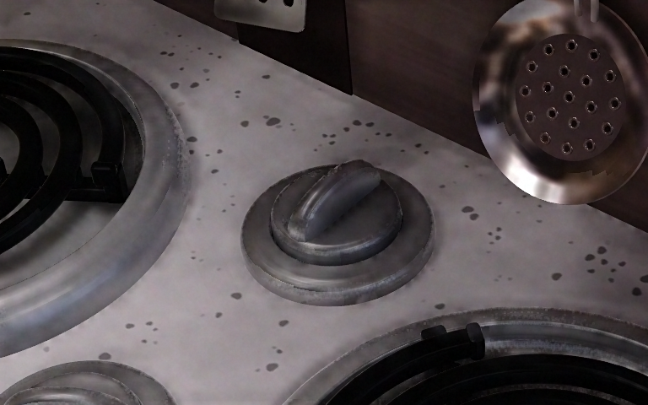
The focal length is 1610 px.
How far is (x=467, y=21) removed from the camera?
43.5 centimetres

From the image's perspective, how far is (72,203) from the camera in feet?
1.486

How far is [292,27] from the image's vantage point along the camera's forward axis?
0.456 metres

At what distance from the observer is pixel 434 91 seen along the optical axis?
0.462 m

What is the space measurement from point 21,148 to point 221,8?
0.070 meters

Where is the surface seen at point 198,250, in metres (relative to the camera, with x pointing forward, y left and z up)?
(0.443, 0.034, -0.013)

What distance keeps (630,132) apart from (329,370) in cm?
9.3

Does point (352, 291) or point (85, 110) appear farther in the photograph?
point (85, 110)

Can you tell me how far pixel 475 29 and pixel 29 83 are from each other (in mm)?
135

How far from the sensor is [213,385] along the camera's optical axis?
40.5 centimetres

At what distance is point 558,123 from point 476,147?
59 millimetres

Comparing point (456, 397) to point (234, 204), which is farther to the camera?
point (234, 204)

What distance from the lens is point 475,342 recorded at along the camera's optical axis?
0.384 m

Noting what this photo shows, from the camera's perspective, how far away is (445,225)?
0.442 m

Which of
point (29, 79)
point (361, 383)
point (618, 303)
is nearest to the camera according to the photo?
point (361, 383)

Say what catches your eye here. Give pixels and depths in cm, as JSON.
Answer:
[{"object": "hanging perforated utensil", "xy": [504, 59], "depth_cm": 41.2}]

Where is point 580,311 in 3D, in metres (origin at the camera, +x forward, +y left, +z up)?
(0.398, -0.063, -0.027)

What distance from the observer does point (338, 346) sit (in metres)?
0.411
